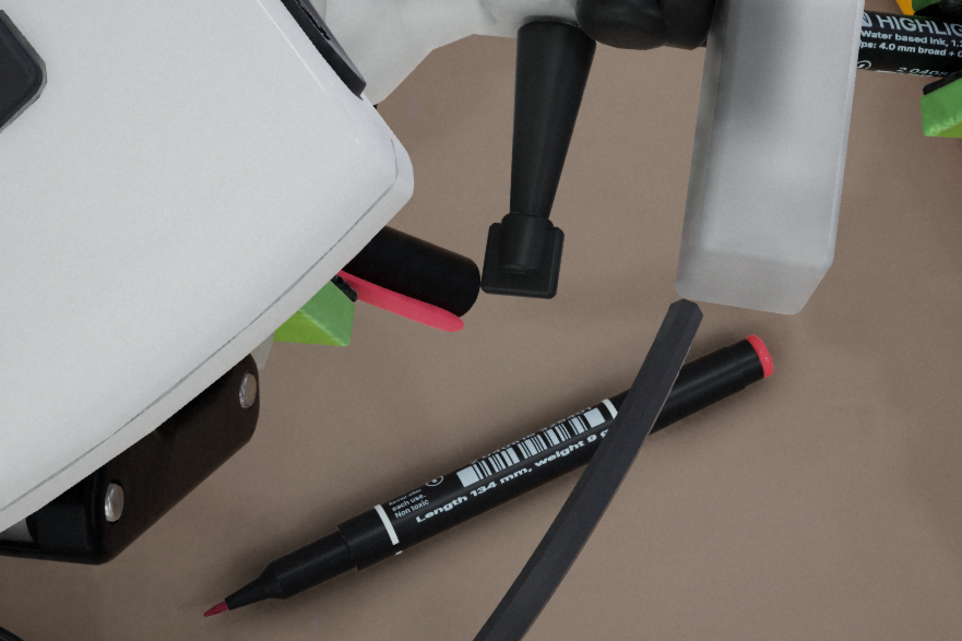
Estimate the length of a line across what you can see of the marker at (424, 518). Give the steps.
Actual size: about 1.1 cm
Opposite edges: (411, 489), (433, 537)
Size in the image = sqrt((433 - 411)^2 + (537 - 489)^2) = 53 px
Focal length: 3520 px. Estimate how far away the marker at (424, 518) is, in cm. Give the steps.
Depth = focal length * actual size / size in the image = 3520 * 1.1 / 53 = 73.1 cm
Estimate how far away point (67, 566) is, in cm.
70.5
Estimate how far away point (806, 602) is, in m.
0.715
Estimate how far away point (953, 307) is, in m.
0.730
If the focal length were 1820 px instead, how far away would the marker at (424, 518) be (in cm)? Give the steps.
Depth = focal length * actual size / size in the image = 1820 * 1.1 / 53 = 37.8 cm
